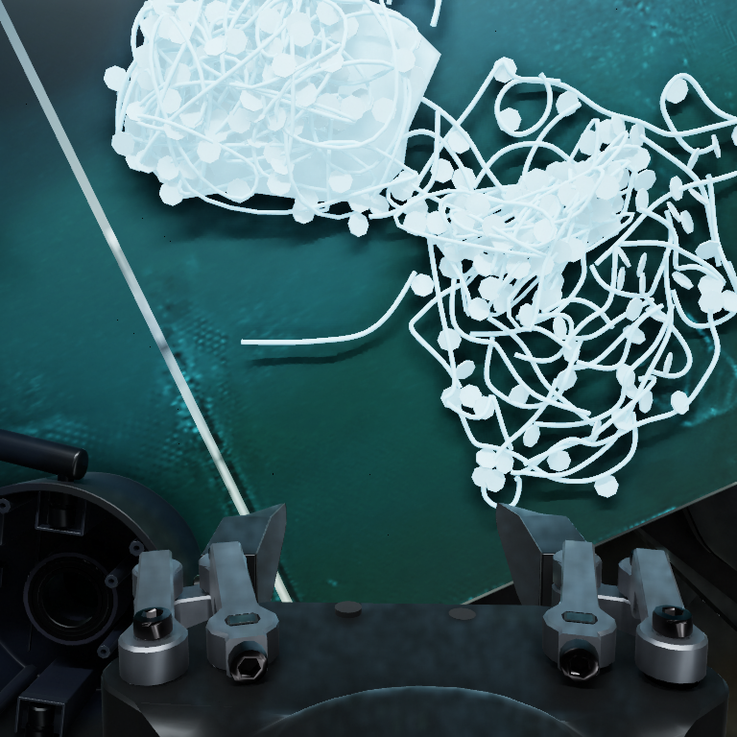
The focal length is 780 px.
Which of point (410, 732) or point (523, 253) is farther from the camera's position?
point (523, 253)

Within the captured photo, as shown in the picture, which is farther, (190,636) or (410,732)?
(190,636)

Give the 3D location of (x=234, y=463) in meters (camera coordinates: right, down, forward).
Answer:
(-0.064, 0.045, 0.375)

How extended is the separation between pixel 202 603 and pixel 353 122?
0.235m

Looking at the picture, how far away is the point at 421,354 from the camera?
0.367 metres

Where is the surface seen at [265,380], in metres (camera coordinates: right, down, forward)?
(-0.049, 0.006, 0.371)

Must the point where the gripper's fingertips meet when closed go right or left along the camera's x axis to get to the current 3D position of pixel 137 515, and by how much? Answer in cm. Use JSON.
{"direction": "left", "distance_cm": 10.4}

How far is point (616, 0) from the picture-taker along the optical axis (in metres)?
0.350

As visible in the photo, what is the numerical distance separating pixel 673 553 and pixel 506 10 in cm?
94.9

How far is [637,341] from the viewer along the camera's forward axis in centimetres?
35.5

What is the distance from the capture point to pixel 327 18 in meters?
0.337

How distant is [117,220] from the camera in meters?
0.368

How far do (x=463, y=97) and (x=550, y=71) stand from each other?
0.133 ft

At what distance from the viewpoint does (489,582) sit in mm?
374

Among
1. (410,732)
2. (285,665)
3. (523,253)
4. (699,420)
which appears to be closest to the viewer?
(410,732)

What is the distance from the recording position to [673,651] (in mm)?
112

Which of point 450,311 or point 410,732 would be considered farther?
point 450,311

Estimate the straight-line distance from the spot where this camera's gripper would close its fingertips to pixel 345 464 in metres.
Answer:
0.141

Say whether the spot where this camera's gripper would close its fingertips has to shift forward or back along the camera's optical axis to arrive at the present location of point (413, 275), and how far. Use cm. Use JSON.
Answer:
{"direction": "forward", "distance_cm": 12.4}

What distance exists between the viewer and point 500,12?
352mm

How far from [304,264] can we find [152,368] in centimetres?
8.9

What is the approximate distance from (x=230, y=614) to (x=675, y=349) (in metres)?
0.294

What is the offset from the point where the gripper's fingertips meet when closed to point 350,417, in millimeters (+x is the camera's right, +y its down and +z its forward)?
(-15, -19, 138)

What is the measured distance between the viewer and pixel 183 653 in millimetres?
115

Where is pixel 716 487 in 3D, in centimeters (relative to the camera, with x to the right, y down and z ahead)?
(16.3, 5.6, 36.6)

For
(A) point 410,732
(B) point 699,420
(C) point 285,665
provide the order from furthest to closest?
(B) point 699,420, (C) point 285,665, (A) point 410,732

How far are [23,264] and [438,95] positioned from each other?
211mm
